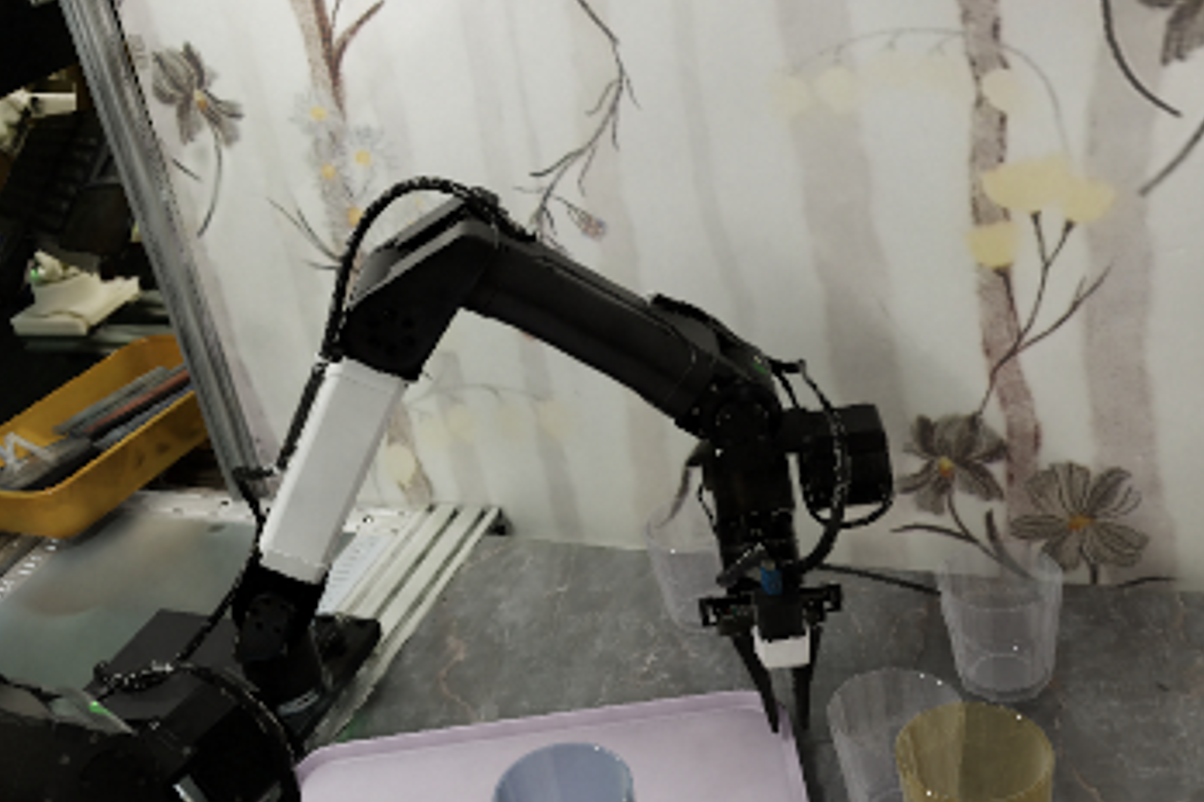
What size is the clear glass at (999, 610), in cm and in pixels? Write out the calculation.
True span: about 11.4 cm
Opposite edges: (999, 543), (999, 701)
Apparent span = 701 - 543 = 158 px
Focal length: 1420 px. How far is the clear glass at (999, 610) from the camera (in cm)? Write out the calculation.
Distance = focal length * true span / apparent span = 1420 * 11.4 / 158 = 102.5 cm
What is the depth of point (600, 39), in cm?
112.3
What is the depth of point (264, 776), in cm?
81.4
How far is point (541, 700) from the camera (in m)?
1.135
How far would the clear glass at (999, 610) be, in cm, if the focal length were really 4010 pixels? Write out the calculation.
Distance = focal length * true span / apparent span = 4010 * 11.4 / 158 = 289.3 cm
